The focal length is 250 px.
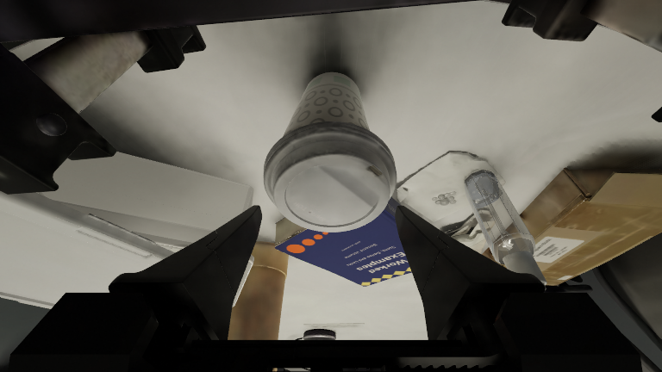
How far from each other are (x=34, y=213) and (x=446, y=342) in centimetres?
27.7

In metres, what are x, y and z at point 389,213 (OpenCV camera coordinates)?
(0.077, 0.037, 0.331)

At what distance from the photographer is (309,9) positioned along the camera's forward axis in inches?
2.92

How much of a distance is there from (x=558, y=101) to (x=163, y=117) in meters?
0.409

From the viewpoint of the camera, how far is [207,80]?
236 millimetres

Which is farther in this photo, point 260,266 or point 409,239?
point 260,266

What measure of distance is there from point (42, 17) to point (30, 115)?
3.5 centimetres

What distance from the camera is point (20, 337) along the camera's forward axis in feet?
3.986

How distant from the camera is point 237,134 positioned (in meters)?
0.284

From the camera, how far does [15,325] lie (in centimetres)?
120.2

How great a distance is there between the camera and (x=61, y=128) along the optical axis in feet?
0.242

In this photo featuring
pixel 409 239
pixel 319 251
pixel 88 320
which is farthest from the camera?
pixel 319 251

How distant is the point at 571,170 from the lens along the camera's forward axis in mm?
322

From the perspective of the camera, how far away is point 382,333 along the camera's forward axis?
1095 millimetres

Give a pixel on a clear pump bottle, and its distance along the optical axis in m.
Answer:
(487, 187), 0.298 m

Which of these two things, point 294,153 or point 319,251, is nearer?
point 294,153

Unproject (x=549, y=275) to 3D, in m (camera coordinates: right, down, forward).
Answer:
(0.385, 0.157, 0.439)

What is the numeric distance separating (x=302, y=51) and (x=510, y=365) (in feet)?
0.772
